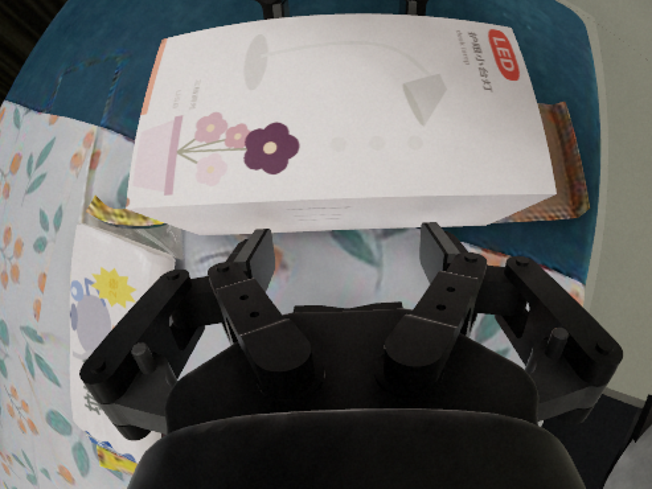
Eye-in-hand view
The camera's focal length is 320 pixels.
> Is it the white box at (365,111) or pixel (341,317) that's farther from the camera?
The white box at (365,111)
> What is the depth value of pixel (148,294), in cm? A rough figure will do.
10 cm
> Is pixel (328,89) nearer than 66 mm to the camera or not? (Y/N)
N
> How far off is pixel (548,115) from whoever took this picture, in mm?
199 mm
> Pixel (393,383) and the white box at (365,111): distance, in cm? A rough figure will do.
11 cm
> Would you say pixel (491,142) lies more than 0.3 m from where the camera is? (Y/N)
N
